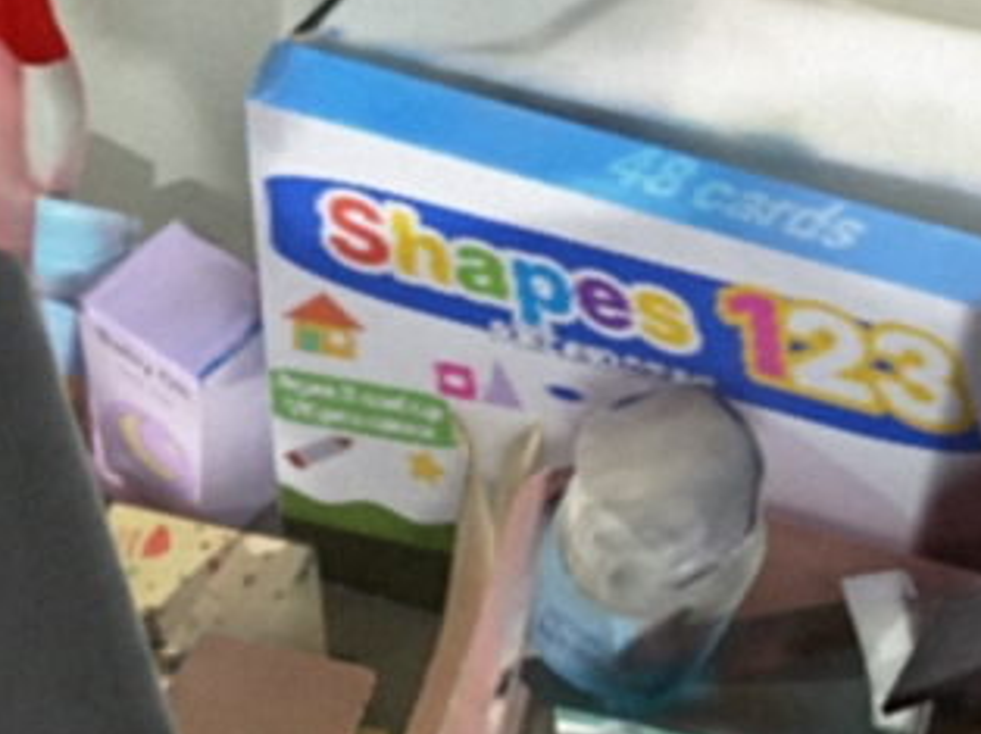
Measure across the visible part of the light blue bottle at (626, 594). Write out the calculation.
Real size ≈ 5.4 cm
Edges: (537, 570), (727, 621)
Size in the image = √((727 - 537)² + (621 - 570)²) = 197 px
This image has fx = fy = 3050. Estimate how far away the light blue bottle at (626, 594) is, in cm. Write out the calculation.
Depth = focal length × real size / size in the image = 3050 × 5.4 / 197 = 83.6 cm
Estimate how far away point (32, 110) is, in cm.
89.6
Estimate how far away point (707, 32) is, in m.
0.803
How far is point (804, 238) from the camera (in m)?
0.785
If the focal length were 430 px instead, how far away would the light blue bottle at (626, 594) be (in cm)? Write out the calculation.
Depth = focal length × real size / size in the image = 430 × 5.4 / 197 = 11.8 cm
